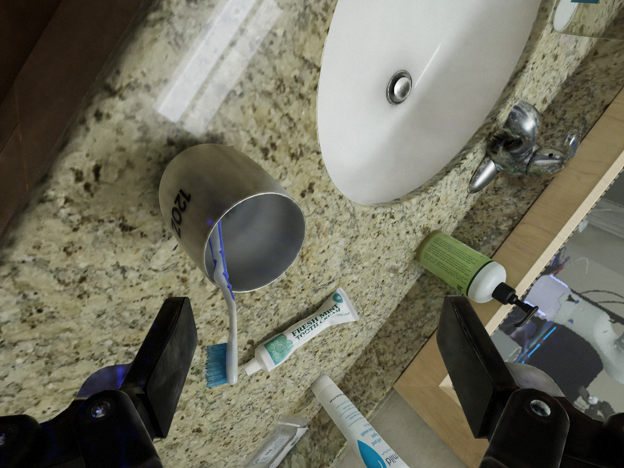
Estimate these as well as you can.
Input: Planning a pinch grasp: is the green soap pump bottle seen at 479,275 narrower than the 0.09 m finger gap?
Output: yes
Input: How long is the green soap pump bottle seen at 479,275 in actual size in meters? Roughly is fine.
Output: 0.13 m
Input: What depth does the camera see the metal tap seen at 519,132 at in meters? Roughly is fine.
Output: 0.47 m
